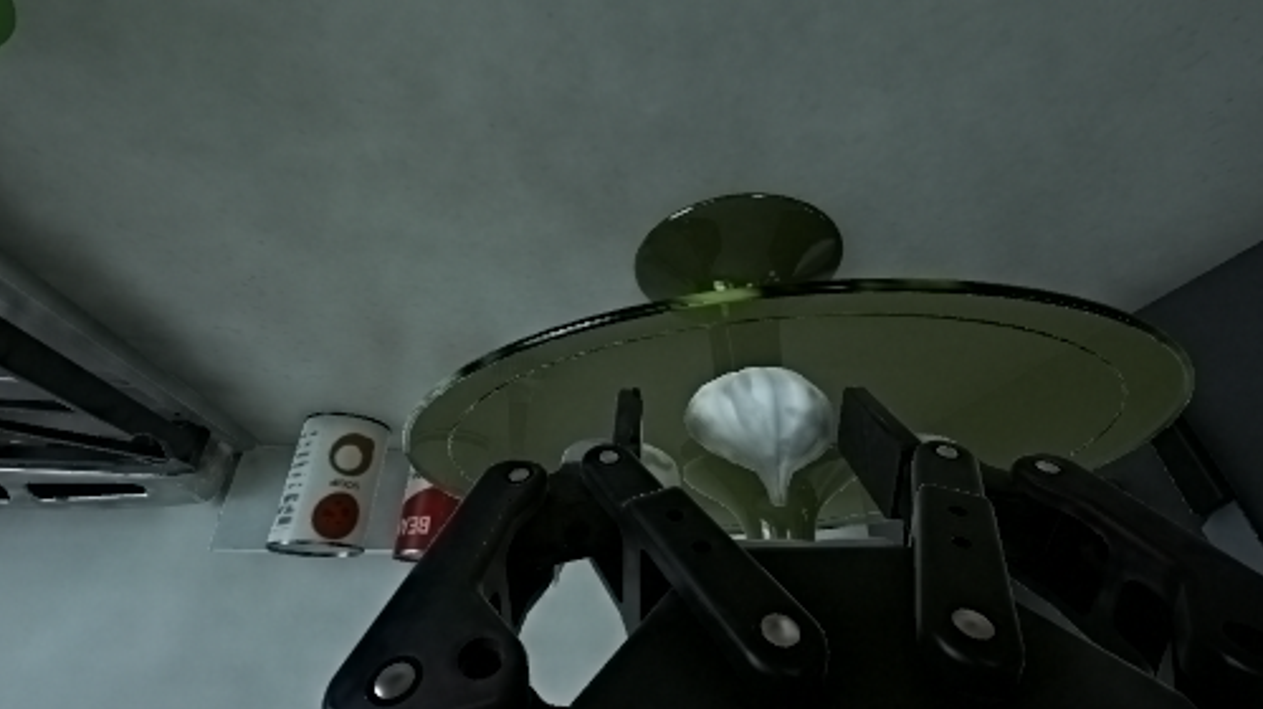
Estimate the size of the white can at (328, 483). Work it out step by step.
Actual span ≈ 13.0 cm
Edges: (312, 556), (345, 413)
Apparent span = √((345 − 312)² + (556 − 413)²) = 147 px
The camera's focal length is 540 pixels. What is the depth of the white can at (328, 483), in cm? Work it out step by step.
Depth = focal length × actual span / apparent span = 540 × 13.0 / 147 = 47.8 cm
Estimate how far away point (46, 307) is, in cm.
31.2
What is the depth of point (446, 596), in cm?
8.1
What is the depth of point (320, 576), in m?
0.527
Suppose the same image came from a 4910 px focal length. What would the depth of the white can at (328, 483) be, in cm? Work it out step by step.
Depth = focal length × actual span / apparent span = 4910 × 13.0 / 147 = 434.2 cm
